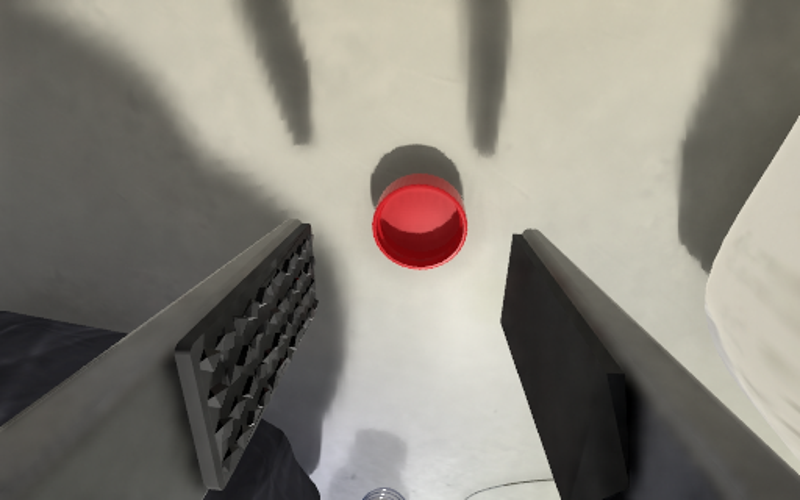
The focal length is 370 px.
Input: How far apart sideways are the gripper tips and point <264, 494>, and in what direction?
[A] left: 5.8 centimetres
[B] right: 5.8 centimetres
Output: A
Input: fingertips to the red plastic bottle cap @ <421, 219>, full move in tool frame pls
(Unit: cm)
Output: Right: 0.2 centimetres; up: 0.3 centimetres; forward: 3.8 centimetres
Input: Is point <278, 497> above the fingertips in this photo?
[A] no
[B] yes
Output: A
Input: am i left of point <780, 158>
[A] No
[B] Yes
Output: B
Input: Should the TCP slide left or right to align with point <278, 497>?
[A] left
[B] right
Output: A
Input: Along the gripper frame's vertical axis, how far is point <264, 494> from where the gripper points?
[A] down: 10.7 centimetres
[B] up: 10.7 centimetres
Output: A
